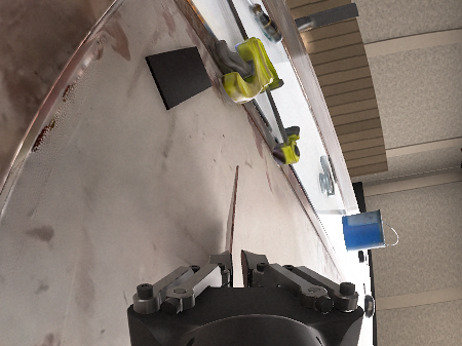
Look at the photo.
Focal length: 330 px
With depth held fixed, what translation aligns the gripper with the yellow green bar clamp at (251, 82)? Roughly is fine. The move is 3 centimetres to the right and 17 centimetres up.
how far is the flat black rectangular slab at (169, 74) off the gripper centerline, left or right? Roughly is fine. About 6 centimetres to the left, I think.
Up-down offset from the TCP line to the flat black rectangular slab, per the wrist camera? Roughly is fine. Jog 15 centimetres up.
Would a 2.9 centimetres advance of the TCP along its approach vector fall short of the flat black rectangular slab? yep
How much more must the gripper move forward for its fingers to be level with the yellow green bar clamp at (251, 82)? Roughly is fine. About 22 centimetres.
